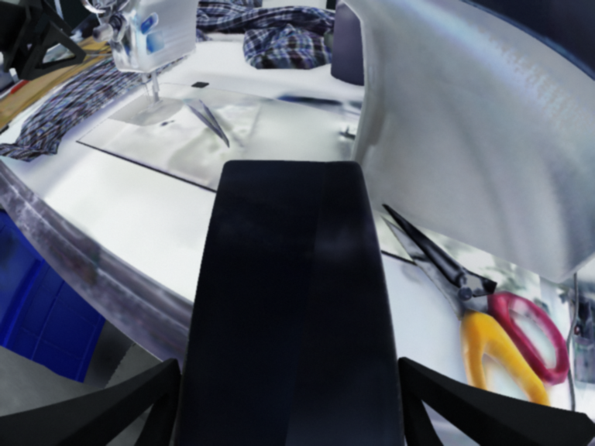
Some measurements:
1. How much further from the camera does the tweezers at [216, 128] appear to be than the scissors at [477, 307]? Tell me briefly.
Roughly 0.114 m farther from the camera.
2. distance camera the point at [290, 412]
Answer in a sentence.
I'd estimate 0.084 m.
3. Report the depth difference of the slide plate at [128, 113] with respect to the point at [398, 108]. Answer in a sentence.
The gap is 0.170 m.
4. What depth would a depth sensor at the camera report for the point at [356, 159]? Tell me briefly.
0.203 m from the camera.
5. If you stretched a string from the slide plate at [128, 113] straight to the point at [312, 296], how long would it be? Answer in a sentence.
That's roughly 0.370 m.
